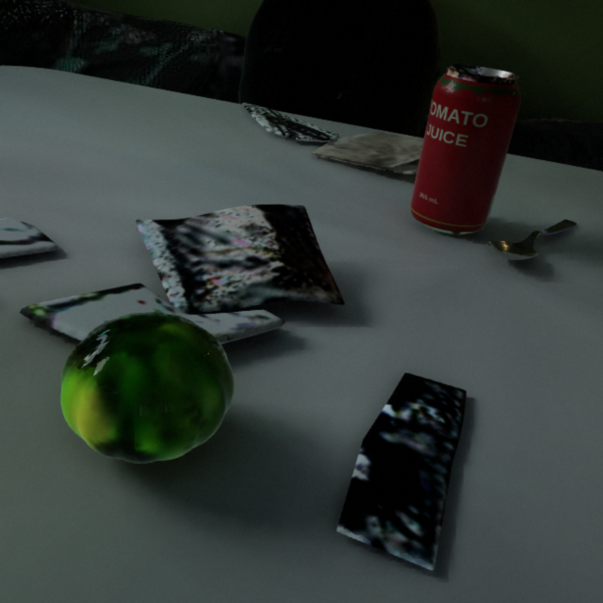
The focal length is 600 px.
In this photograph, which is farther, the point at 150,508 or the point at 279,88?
the point at 279,88

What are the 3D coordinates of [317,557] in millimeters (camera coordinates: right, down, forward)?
(5, 88, 207)

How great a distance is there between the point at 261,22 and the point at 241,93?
15.4cm

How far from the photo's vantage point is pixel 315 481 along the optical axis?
0.238m

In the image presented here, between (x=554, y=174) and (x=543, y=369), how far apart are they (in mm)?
442

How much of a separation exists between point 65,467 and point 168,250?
0.173m

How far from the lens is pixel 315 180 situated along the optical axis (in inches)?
22.78

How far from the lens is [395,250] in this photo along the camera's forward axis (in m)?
0.451

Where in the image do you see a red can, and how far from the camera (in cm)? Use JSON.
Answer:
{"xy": [464, 199], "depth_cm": 46.9}

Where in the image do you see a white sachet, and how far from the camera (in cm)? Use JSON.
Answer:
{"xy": [16, 245], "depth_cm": 37.5}

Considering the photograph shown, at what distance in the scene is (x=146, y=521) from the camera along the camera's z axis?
0.698 ft

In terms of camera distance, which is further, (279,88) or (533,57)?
(533,57)

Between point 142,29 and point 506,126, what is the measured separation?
1102mm

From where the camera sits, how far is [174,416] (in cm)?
21.1

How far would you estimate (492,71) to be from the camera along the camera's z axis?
0.475 meters

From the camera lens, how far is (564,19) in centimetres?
117.6

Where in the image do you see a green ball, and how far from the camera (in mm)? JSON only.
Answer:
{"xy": [149, 368], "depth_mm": 212}

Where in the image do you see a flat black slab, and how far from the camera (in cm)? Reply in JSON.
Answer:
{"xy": [413, 426], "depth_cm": 26.6}

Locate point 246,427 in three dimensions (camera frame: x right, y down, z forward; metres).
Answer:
(-0.024, 0.055, 0.261)

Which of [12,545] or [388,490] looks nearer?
[12,545]

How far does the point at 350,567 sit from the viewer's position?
0.673 feet

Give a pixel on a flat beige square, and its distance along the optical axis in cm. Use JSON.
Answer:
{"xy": [367, 149], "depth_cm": 66.6}
